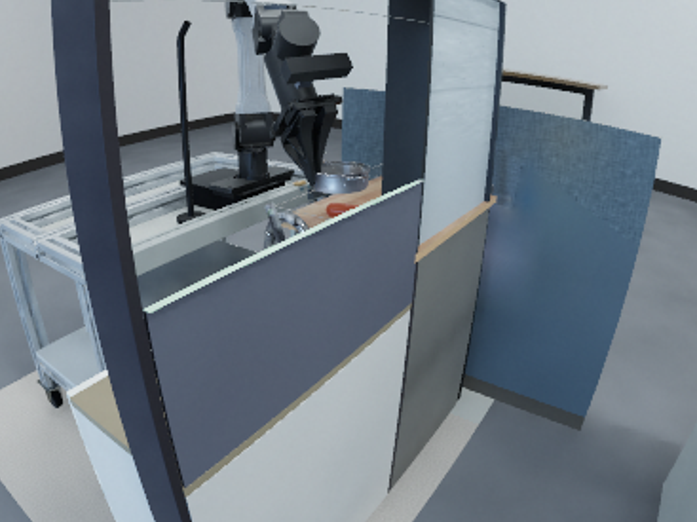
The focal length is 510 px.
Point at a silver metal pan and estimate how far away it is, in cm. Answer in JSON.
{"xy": [337, 181], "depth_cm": 71.7}
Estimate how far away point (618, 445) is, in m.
1.042
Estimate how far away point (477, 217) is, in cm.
92.2
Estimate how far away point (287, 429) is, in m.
0.556
